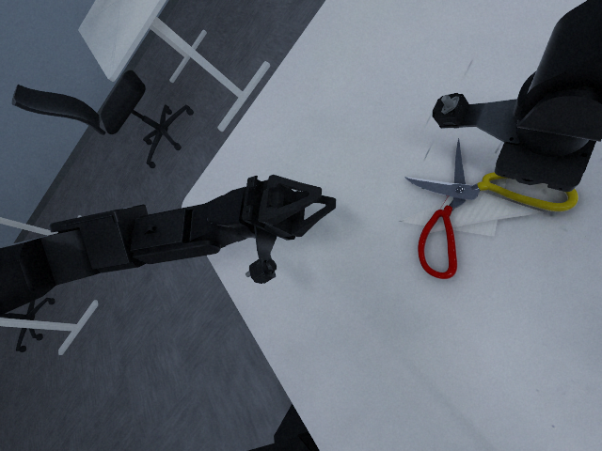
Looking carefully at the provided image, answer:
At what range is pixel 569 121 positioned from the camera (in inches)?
9.11

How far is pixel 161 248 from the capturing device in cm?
54.2

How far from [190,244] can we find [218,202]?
0.089 metres

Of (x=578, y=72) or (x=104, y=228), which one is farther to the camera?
(x=104, y=228)

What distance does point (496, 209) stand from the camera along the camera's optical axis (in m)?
0.431

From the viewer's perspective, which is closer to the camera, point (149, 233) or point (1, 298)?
point (1, 298)

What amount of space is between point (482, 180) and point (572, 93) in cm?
24.8

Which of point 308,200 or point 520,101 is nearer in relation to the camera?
point 520,101

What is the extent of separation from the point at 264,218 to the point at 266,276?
0.081 meters

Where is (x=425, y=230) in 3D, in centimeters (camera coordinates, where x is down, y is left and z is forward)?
(0.7, -17.6, 46.6)

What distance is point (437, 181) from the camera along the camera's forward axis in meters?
0.484

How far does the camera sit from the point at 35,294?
0.471 meters

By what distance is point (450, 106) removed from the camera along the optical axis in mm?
325

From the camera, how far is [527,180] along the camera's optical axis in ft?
1.227

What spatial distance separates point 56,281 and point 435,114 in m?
0.634

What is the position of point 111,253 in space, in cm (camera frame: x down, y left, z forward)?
(4.7, 32.0, 55.5)

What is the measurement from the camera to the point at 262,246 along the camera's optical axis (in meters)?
0.461
